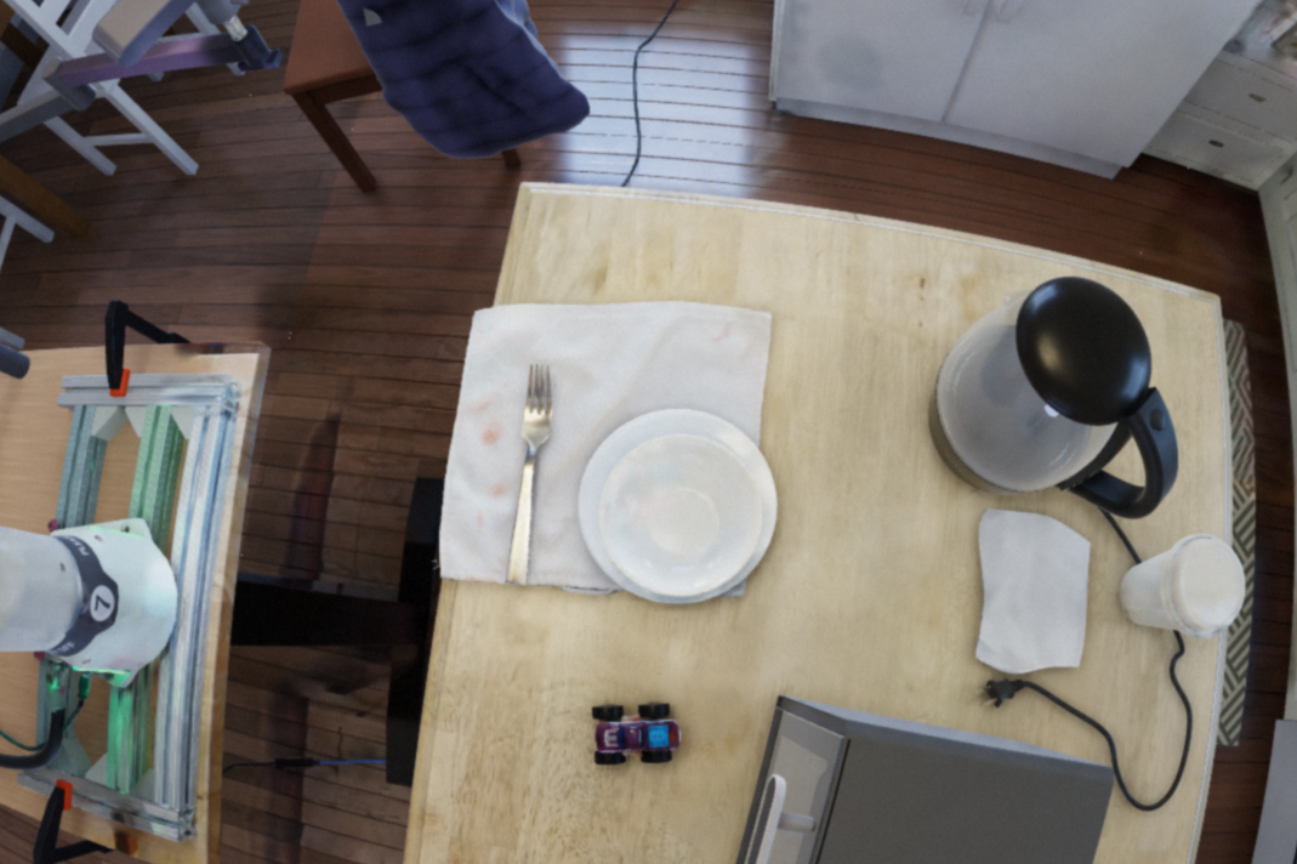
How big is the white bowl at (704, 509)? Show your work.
Real size ≈ 13.7 cm
Edges: (598, 515), (761, 515)
Apparent size = 761 - 598 = 163 px
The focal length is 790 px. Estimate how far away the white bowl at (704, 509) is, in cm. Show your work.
Distance = focal length · real size / apparent size = 790 · 13.7 / 163 = 66.4 cm
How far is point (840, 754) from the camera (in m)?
0.47
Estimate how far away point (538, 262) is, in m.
0.76
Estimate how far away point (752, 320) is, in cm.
72.0
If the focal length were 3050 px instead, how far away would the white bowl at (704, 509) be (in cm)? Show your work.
Distance = focal length · real size / apparent size = 3050 · 13.7 / 163 = 256.3 cm
